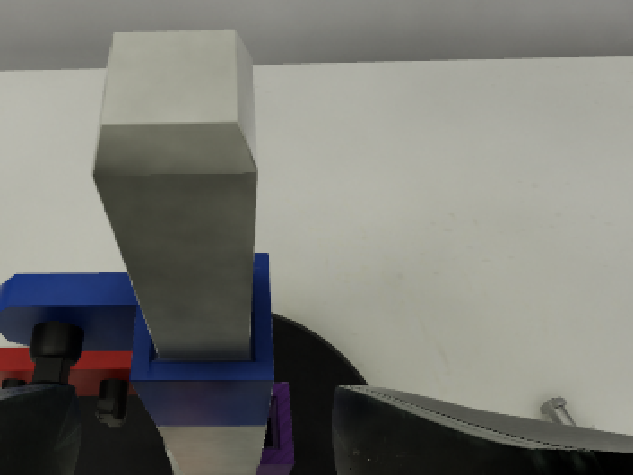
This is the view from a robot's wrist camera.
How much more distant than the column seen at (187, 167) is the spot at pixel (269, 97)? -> 42.4 centimetres
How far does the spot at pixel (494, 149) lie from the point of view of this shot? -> 48.1 centimetres
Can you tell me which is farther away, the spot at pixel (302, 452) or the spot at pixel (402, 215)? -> the spot at pixel (402, 215)
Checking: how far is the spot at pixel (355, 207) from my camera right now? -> 43.5 centimetres
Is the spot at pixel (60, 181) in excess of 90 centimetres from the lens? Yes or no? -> no
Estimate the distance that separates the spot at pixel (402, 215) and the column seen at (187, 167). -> 38.6 centimetres
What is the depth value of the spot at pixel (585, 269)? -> 43.3 centimetres
